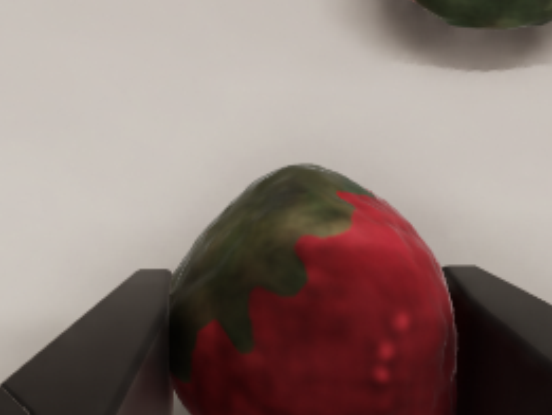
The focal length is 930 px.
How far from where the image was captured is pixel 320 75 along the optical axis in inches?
4.98

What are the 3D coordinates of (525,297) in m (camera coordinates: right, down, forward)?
(0.026, 0.009, 0.098)

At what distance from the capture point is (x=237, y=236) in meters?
0.095

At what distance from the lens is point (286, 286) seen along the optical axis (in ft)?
0.291

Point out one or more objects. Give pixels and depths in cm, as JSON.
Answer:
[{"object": "strawberry", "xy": [311, 356], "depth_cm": 8.8}]

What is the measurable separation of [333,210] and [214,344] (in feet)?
0.058

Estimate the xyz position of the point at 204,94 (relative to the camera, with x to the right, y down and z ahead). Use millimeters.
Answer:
(-10, -15, 126)

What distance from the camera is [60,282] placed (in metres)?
0.124

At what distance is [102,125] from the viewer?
0.126 meters

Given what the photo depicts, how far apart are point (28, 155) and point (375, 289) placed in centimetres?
5.8

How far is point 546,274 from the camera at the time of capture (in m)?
0.124

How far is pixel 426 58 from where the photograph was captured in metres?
0.127

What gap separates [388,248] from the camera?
9.3 cm

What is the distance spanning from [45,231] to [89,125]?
0.051ft
